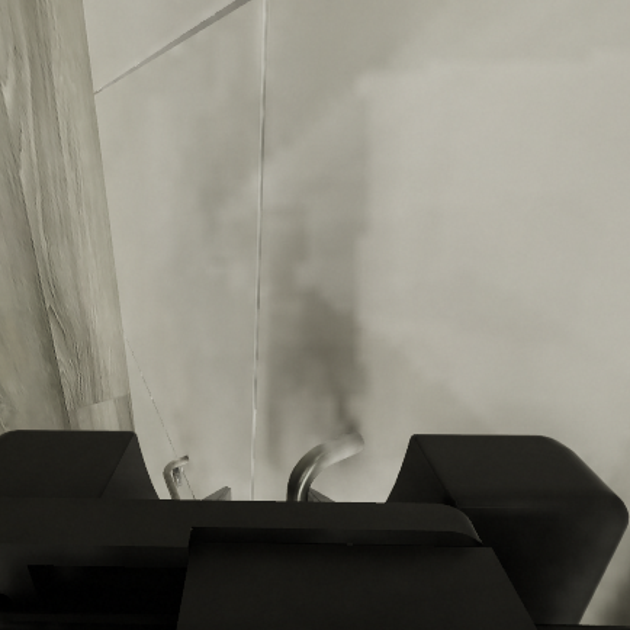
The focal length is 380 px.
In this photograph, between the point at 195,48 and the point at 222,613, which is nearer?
the point at 222,613

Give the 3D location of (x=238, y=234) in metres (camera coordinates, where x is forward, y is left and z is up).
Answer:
(0.198, 0.044, 0.045)

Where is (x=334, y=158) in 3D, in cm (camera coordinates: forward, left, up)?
(12.8, -0.4, 5.3)

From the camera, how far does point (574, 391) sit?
88 millimetres

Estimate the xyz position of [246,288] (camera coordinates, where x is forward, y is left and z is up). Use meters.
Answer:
(0.203, 0.041, 0.016)

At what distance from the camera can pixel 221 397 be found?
0.890 feet

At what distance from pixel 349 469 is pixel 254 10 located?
0.189m

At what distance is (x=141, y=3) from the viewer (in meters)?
0.260

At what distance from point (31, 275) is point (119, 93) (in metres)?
0.466

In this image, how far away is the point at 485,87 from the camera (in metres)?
0.087

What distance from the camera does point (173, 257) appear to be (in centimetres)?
31.1

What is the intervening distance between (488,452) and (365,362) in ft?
0.278

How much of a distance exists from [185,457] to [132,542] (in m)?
0.402

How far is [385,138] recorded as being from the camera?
0.361 ft

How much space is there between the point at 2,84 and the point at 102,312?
44.5 cm

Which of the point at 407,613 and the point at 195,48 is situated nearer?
the point at 407,613

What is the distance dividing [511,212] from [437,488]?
6.4 cm

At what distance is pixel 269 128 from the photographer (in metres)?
0.155

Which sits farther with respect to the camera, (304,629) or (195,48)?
(195,48)

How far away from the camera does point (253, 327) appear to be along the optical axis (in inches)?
8.07

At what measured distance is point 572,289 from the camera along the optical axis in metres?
0.084
